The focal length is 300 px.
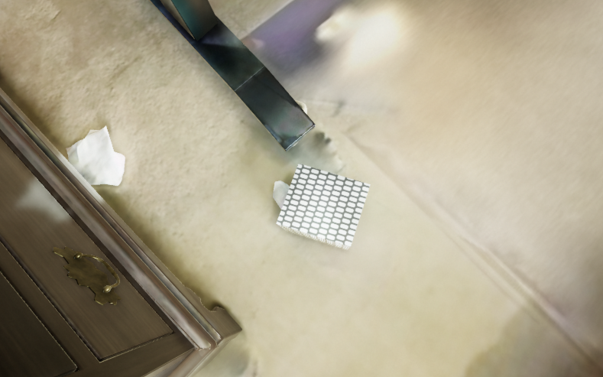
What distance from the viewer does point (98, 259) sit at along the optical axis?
1.395 ft

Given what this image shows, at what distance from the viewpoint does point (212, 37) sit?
57.1 cm

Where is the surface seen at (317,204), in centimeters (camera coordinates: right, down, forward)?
(2.8, 3.0, 49.5)

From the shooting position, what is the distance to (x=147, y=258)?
50.6 cm

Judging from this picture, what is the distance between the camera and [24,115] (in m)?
0.633

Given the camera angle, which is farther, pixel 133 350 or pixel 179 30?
pixel 179 30

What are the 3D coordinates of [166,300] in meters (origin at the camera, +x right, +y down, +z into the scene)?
(-0.207, 0.176, 0.466)

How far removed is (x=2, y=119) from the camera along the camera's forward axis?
0.582 m

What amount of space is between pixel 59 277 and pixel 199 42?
0.430 meters

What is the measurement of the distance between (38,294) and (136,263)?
0.576 ft

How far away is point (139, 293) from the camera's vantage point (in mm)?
450

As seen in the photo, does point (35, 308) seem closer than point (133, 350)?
Yes

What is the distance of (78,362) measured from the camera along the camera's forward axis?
0.913 ft

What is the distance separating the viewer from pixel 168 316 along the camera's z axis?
17.75 inches

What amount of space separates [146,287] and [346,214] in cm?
33.4

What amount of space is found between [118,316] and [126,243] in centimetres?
16.9

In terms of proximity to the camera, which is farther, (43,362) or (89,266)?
(89,266)

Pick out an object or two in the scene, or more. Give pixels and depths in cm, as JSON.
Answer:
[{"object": "dresser drawer", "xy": [95, 305], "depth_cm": 35.8}, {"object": "crumpled tissue", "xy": [85, 157], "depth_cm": 67.3}]
